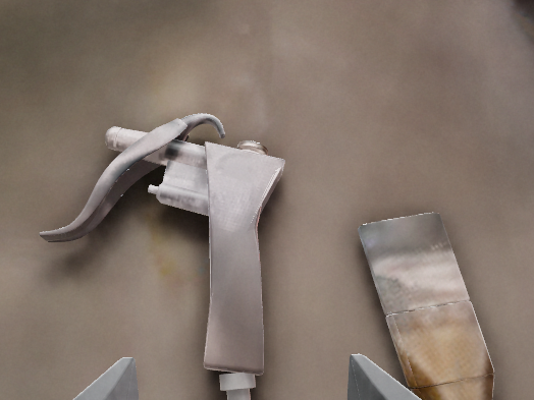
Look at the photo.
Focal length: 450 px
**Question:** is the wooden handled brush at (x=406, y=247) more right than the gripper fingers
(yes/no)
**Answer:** Yes

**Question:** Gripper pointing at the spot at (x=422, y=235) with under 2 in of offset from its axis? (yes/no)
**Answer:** No

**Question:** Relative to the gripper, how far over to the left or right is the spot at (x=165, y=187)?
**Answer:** That's 3 cm left.

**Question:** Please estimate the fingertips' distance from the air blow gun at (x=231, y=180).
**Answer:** 11 cm in a straight line.

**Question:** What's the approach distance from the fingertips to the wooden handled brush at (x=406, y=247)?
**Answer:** 9 cm in the pointing direction.

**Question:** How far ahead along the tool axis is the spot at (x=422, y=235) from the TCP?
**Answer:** Something like 10 cm.

